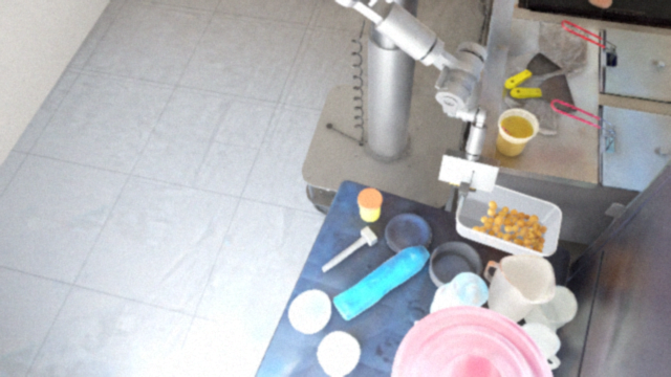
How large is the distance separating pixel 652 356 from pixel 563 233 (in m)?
0.98

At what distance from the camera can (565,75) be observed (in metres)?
1.67

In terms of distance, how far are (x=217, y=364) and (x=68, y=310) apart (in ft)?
2.41

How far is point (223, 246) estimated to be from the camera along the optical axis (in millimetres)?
2412

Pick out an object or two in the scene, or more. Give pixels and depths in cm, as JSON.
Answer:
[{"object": "translucent plastic tray", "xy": [479, 206], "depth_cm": 159.1}, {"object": "off-white pitcher", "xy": [512, 293], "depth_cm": 129.6}, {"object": "yellow jar", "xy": [374, 198], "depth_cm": 157.0}, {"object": "grey cloth", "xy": [563, 47], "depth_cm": 173.3}, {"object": "yellow handled scraper", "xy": [542, 64], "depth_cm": 169.7}]

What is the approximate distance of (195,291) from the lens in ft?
7.59

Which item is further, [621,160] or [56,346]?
[56,346]

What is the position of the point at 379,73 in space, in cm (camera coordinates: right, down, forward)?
(14.2, -37.4, 169.6)

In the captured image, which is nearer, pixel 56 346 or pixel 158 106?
pixel 56 346

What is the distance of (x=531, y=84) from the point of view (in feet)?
5.45

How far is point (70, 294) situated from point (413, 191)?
1595 mm

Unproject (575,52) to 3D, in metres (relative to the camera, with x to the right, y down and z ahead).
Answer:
(0.788, -0.447, 1.715)

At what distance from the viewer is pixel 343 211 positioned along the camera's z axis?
1673mm

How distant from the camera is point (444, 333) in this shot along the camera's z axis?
3.626 ft

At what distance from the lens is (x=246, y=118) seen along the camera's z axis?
276.9 centimetres

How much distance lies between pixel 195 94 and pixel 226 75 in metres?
0.21

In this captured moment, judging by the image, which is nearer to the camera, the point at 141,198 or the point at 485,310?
the point at 485,310

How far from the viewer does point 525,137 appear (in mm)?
1475
